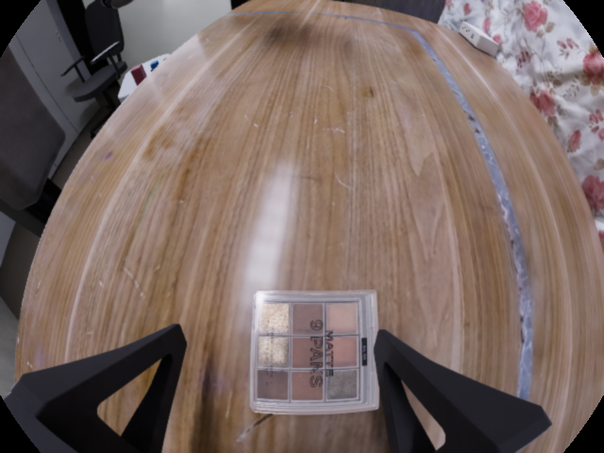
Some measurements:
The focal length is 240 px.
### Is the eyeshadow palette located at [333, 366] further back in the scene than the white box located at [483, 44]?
no

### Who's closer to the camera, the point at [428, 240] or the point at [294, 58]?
the point at [428, 240]

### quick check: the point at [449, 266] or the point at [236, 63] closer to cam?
the point at [449, 266]

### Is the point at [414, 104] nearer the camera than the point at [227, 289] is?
no

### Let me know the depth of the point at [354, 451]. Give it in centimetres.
9.3 centimetres

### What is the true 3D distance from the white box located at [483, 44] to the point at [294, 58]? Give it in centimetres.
57.2 centimetres

